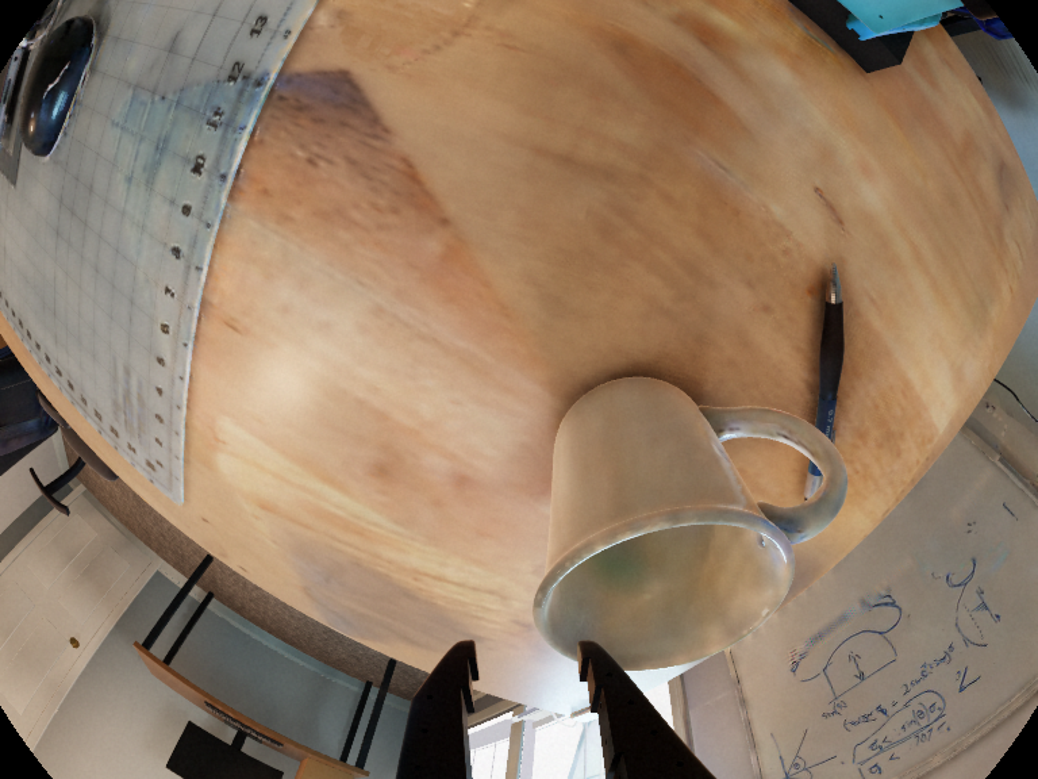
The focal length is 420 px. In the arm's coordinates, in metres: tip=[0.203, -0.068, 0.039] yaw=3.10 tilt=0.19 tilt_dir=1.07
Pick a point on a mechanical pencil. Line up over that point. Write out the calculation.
Mechanical pencil: at (827, 400)
Going straight down, the gripper lands at: (537, 440)
Offset right in the picture: about 0.141 m
Offset up in the picture: about 0.032 m
Picture right, in the arm's axes = (cos(yaw), sin(yaw)) = (cos(3.10), sin(3.10)) = (-0.999, 0.042)
Picture up, in the arm's axes = (-sin(yaw), cos(yaw)) = (-0.042, -0.999)
Move = offset right * picture right + offset up * picture up = 0.141 * (-0.999, 0.042) + 0.032 * (-0.042, -0.999) = (-0.142, -0.026) m
Goal = tip + move = (0.203, -0.068) + (-0.142, -0.026) = (0.061, -0.094) m
Distance to move = sqrt((-0.142)^2 + (-0.026)^2) = 0.144 m
Lined up before moving (within 0.02 m)? 0.144 >= 0.02, so no
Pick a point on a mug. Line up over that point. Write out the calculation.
Mug: at (657, 472)
Going straight down, the gripper lands at: (537, 440)
Offset right in the picture: about 0.035 m
Offset up in the picture: about 0.039 m, after correcting for the viewing angle (in raw pixels, the point is below the landing spot)
Picture right, in the arm's axes = (cos(yaw), sin(yaw)) = (cos(3.10), sin(3.10)) = (-0.999, 0.042)
Picture up, in the arm's axes = (-sin(yaw), cos(yaw)) = (-0.042, -0.999)
Move = offset right * picture right + offset up * picture up = 0.035 * (-0.999, 0.042) + 0.039 * (-0.042, -0.999) = (-0.037, -0.037) m
Goal = tip + move = (0.203, -0.068) + (-0.037, -0.037) = (0.166, -0.105) m
Distance to move = sqrt((-0.037)^2 + (-0.037)^2) = 0.052 m
Lined up before moving (within 0.02 m)? 0.052 >= 0.02, so no
